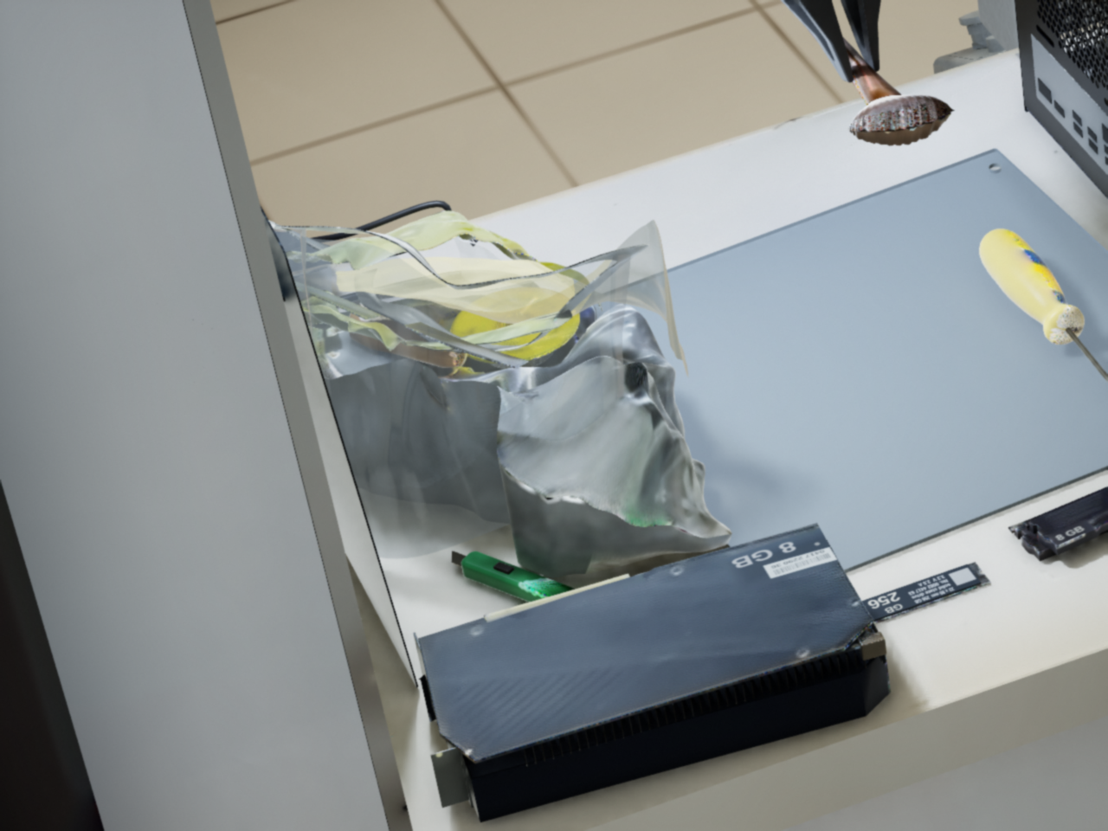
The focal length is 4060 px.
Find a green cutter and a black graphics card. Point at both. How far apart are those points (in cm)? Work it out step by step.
Green cutter: pixel (479, 563), depth ≈ 238.8 cm
Black graphics card: pixel (687, 698), depth ≈ 220.3 cm
Gap across the image ≈ 13.4 cm
Depth gap = 238.8 - 220.3 = 18.5 cm
Distance = √(gap across the image² + depth gap²) = √(13.4² + 18.5²) = 22.8 cm
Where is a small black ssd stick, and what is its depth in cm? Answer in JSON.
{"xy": [925, 589], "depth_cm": 232.4}
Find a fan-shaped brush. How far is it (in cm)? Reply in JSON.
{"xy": [887, 112], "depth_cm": 238.1}
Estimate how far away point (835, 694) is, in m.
2.233
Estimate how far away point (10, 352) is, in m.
1.927
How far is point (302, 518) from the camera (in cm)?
203.5
